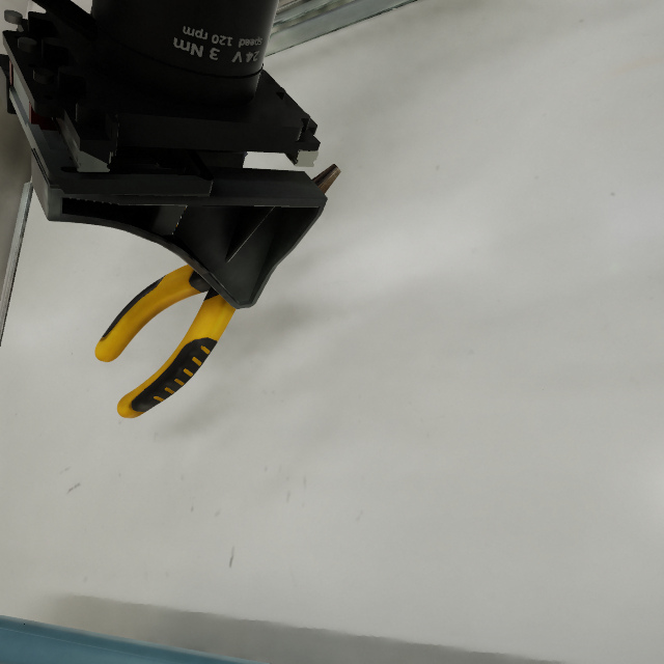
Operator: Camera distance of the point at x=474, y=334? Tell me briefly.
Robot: Somewhere near 30.3 centimeters.
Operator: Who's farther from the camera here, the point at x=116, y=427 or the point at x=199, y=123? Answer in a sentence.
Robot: The point at x=116, y=427 is further away.
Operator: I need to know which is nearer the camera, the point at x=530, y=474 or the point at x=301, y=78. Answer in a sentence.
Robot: Pretty sure it's the point at x=530, y=474.
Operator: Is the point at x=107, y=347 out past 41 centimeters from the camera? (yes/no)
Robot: no
